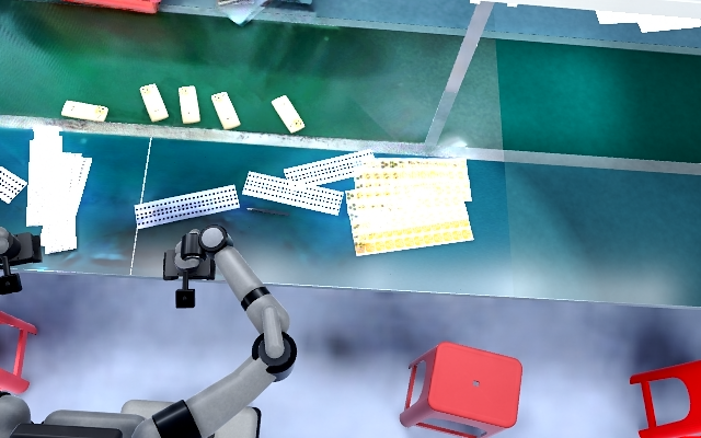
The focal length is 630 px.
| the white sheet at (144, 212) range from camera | 1.85 metres |
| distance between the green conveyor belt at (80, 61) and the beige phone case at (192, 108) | 0.41 metres |
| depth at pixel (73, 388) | 2.36 metres |
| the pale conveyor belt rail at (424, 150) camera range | 2.01 metres |
